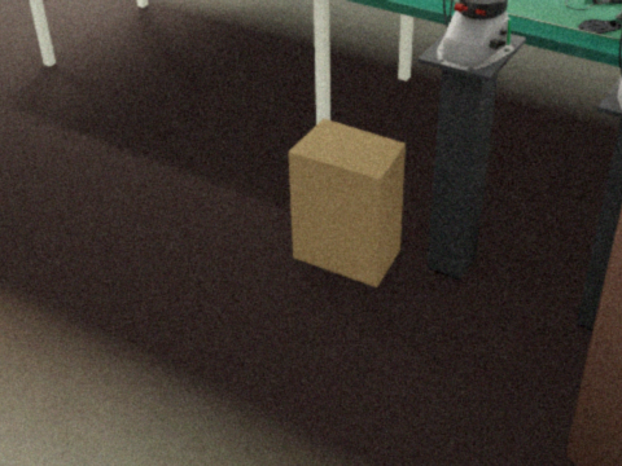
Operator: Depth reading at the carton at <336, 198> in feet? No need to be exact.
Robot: Roughly 9 ft from the viewpoint.
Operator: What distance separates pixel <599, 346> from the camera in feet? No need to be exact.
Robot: Looks like 7 ft.
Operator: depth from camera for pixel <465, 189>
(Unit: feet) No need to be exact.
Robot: Depth: 9 ft.
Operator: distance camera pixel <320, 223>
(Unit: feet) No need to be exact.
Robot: Roughly 9 ft from the viewpoint.
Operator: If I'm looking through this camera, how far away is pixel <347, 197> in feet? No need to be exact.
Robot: It's about 9 ft away.
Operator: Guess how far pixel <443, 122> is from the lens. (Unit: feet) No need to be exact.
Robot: The camera is 8 ft from pixel <443, 122>.
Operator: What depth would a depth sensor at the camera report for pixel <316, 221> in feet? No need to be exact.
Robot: Its depth is about 9 ft.
